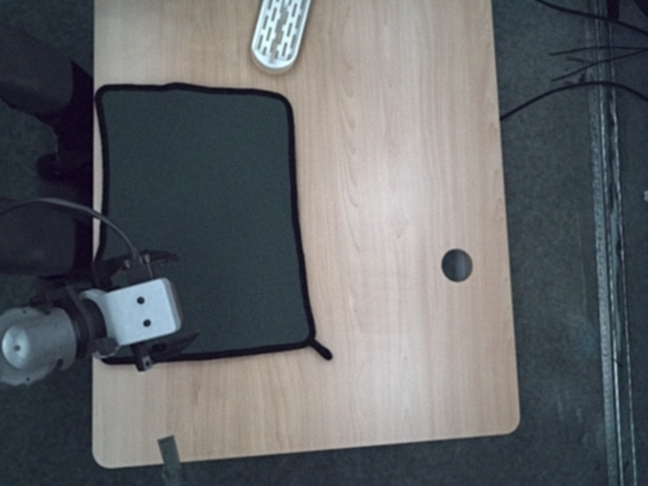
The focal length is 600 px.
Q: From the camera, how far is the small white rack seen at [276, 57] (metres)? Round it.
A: 0.9
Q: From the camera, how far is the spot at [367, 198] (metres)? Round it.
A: 0.9
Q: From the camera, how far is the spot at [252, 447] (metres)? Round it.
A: 0.8
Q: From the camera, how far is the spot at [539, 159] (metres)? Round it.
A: 1.7
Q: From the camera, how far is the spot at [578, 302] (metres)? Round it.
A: 1.6
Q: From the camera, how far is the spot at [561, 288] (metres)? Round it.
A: 1.6
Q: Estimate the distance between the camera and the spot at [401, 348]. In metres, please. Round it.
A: 0.9
